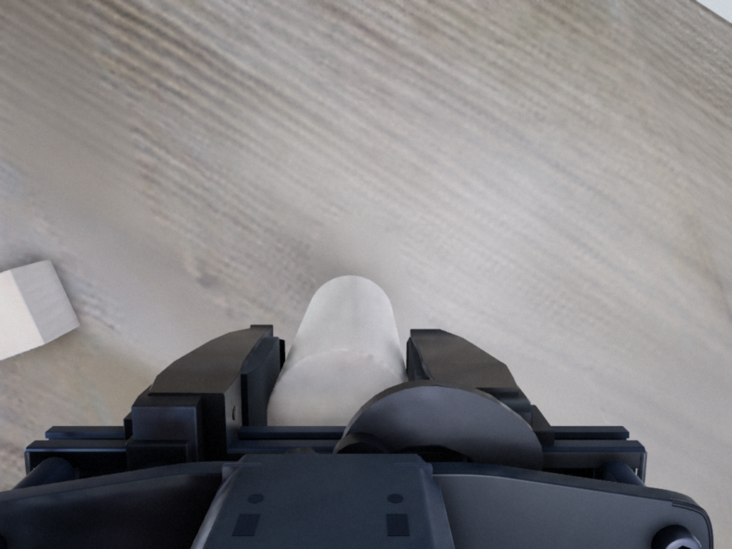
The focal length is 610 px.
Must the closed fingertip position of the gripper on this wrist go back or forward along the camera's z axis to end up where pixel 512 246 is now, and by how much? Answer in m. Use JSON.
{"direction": "forward", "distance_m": 0.096}

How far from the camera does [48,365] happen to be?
24.9 cm

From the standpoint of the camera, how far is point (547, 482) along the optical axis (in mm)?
79

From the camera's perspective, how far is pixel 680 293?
9.58 inches

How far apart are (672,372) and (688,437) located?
0.097 ft

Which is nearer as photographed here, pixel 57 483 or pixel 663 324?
pixel 57 483

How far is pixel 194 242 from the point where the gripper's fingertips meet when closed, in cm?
12.0

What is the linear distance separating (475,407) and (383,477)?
0.019 meters

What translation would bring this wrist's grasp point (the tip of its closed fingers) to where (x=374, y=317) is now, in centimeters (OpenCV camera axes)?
(0.7, -1.3, 0.6)

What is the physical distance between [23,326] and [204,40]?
0.124 meters

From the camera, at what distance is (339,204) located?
238 mm

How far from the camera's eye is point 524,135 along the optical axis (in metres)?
0.233

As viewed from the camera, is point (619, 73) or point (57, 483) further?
point (619, 73)

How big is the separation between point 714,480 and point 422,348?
0.204 metres

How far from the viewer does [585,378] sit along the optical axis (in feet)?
0.818

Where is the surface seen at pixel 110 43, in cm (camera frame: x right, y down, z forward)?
(-9.6, -8.7, 22.8)

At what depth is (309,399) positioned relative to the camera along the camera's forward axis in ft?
0.385

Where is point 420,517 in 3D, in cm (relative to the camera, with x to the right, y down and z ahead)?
(0.6, 2.7, 6.6)

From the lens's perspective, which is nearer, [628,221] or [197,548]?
[197,548]

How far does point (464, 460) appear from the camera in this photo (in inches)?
3.65

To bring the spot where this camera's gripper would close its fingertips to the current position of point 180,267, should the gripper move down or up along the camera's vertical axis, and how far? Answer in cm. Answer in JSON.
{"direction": "up", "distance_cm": 2.7}

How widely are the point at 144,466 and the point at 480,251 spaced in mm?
173

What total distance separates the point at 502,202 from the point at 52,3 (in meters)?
0.186

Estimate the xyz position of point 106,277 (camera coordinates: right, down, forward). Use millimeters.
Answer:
(-104, 1, 243)

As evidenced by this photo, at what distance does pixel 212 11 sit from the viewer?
22.6 cm
